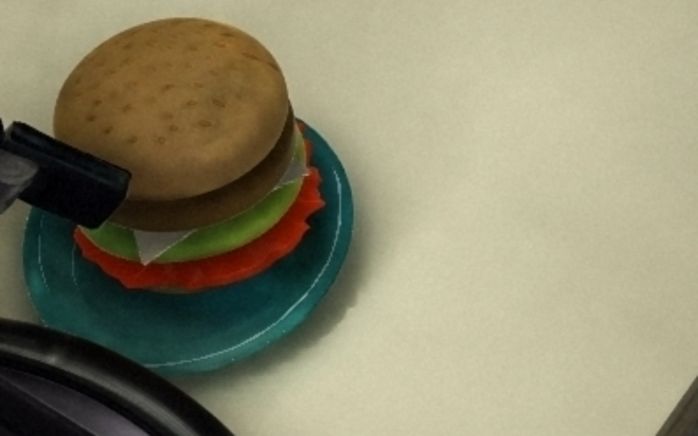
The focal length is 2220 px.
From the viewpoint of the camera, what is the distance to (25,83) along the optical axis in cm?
72.3

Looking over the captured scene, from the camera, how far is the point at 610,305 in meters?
0.649

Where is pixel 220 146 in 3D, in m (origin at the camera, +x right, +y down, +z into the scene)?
(-0.035, -0.020, 0.612)

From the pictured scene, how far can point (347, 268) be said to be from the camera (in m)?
0.665

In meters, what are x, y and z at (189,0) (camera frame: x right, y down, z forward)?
(-0.053, -0.073, 0.741)

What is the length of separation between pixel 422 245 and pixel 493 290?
0.089 ft

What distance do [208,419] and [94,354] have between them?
39 millimetres

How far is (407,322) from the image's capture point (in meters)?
0.651

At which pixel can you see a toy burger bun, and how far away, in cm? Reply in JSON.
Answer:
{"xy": [187, 74], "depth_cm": 62.0}

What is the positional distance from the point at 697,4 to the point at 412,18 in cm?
9.2

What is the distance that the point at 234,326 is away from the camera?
64.9 cm

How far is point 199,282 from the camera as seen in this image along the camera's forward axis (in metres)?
0.635

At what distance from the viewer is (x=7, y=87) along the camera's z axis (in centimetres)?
72.2

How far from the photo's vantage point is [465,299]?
0.655m

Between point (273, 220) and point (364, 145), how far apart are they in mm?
66
